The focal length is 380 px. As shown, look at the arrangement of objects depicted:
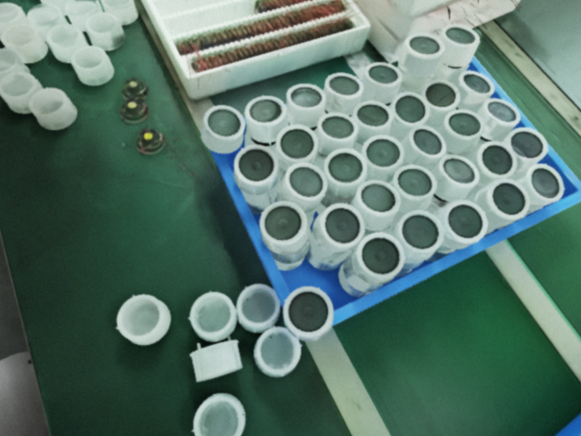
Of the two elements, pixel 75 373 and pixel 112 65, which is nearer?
pixel 75 373

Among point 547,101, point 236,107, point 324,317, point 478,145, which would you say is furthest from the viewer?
point 547,101

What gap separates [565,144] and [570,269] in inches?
10.96

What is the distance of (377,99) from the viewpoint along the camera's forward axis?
2.098 ft

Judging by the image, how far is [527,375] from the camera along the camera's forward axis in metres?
0.585

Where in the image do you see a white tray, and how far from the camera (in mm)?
[235, 8], 797 mm

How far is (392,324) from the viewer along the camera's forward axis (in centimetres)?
59.6

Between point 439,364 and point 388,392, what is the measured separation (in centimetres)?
9.3

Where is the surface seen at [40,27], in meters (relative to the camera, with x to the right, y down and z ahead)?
(-0.482, -0.367, 0.733)

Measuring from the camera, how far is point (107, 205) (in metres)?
0.632

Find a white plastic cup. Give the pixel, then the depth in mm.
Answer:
(223, 355), 498 mm

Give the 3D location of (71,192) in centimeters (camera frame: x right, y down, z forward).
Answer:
(-36.6, -4.2, 63.5)

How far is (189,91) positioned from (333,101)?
28.2cm

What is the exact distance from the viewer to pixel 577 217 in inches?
28.04

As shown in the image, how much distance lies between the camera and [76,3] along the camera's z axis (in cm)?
78.1

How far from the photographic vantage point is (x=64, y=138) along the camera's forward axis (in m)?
0.676

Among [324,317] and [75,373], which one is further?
[75,373]

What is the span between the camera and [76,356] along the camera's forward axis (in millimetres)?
536

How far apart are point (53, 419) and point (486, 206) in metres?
0.668
